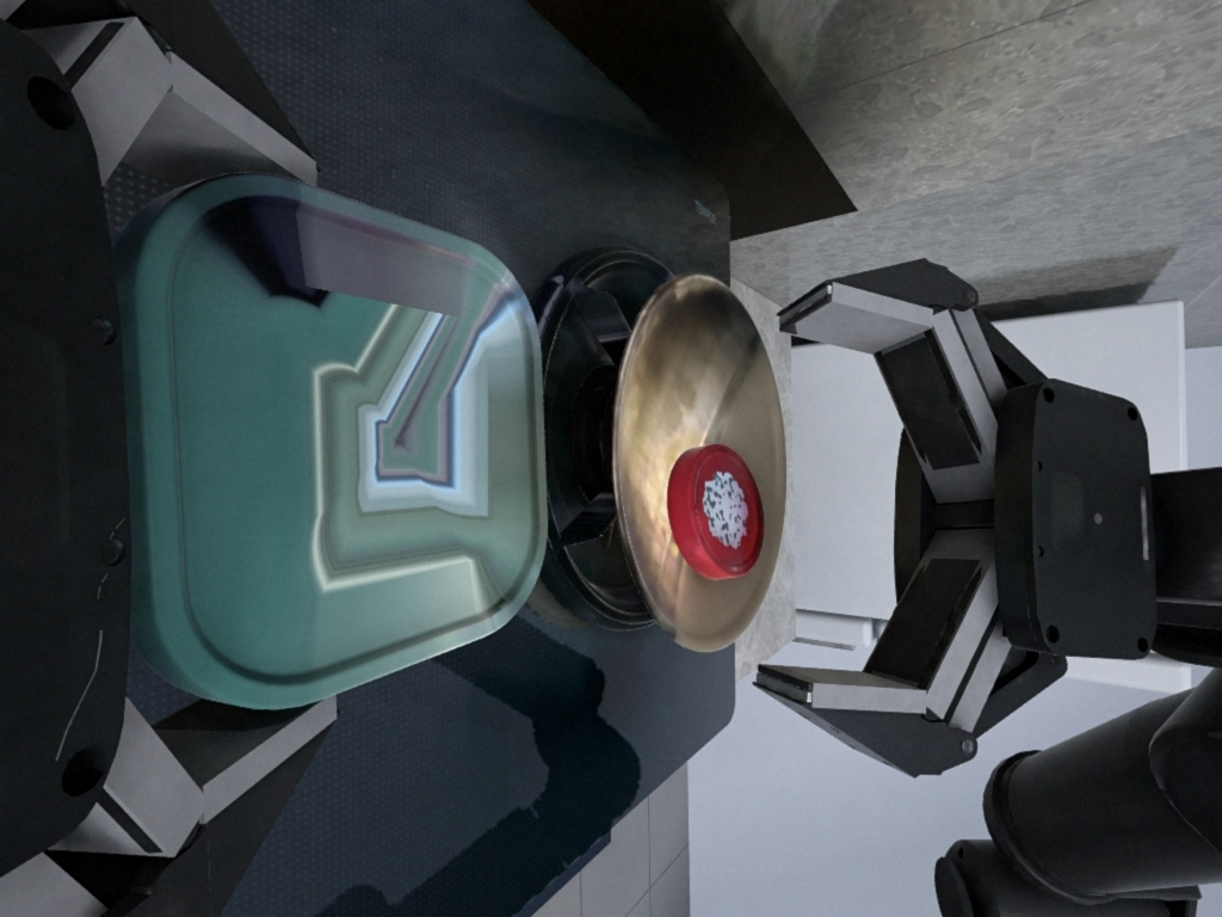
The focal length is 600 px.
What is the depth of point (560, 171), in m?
0.296
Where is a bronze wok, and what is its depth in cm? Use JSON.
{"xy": [714, 340], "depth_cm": 37.2}
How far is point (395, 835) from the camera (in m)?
0.212
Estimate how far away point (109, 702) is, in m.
0.065
